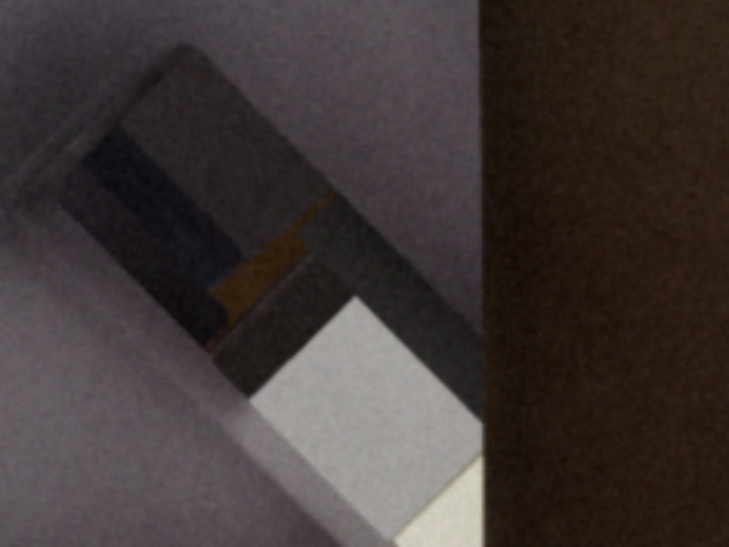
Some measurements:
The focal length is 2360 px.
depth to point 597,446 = 9.8 centimetres
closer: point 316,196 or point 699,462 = Point 699,462
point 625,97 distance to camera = 9.7 centimetres
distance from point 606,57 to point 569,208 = 0.6 centimetres
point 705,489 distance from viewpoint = 9.8 centimetres
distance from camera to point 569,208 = 9.7 centimetres
